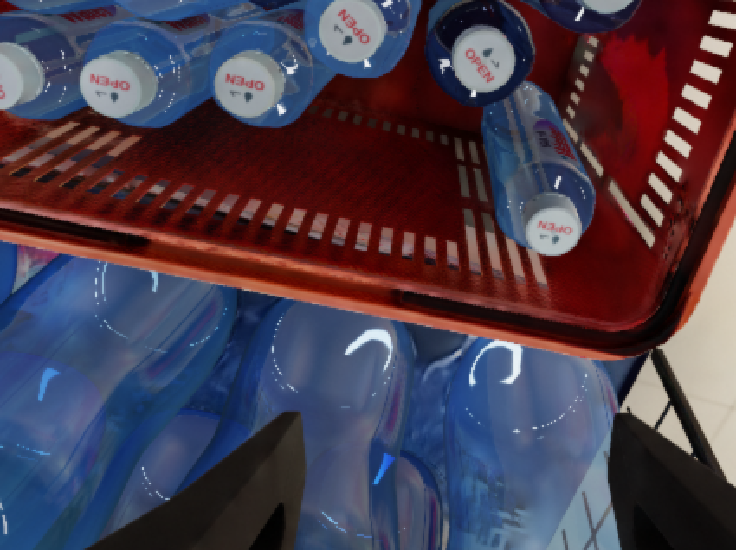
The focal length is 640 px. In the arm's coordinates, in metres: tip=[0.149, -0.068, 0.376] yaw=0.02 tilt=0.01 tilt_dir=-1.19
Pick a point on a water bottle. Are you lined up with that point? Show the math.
Water bottle: at (461, 51)
Going straight down, the gripper lands at: (444, 50)
Offset right in the image: about 0.007 m
Offset up in the image: about 0.033 m
Image right, in the arm's axes = (cos(yaw), sin(yaw)) = (cos(0.02), sin(0.02)) = (1.000, 0.020)
Image up, in the arm's axes = (-sin(yaw), cos(yaw)) = (-0.020, 1.000)
Move = offset right * image right + offset up * image up = 0.007 * (1.000, 0.020) + 0.033 * (-0.020, 1.000) = (0.006, 0.033) m
Goal = tip + move = (0.149, -0.068) + (0.006, 0.033) = (0.155, -0.035) m
Distance to move = sqrt(0.006^2 + 0.033^2) = 0.034 m
Lined up (within 0.02 m)? 0.034 >= 0.02, so no
